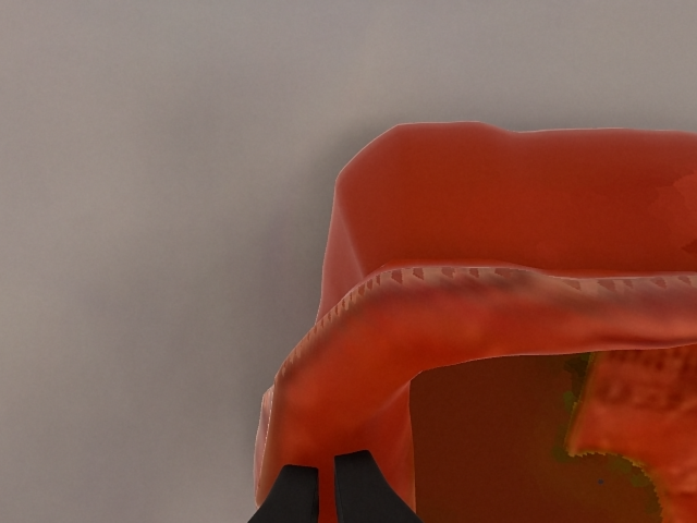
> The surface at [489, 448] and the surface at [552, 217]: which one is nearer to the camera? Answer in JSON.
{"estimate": "surface at [552, 217]"}
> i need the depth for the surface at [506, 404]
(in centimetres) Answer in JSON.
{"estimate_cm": 20.2}
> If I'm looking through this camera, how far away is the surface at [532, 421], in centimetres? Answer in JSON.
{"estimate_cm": 20.2}
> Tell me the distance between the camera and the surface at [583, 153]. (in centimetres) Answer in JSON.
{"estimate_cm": 13.5}
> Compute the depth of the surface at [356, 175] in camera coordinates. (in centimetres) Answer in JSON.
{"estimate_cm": 14.8}
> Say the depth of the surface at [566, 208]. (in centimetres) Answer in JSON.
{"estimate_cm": 12.0}
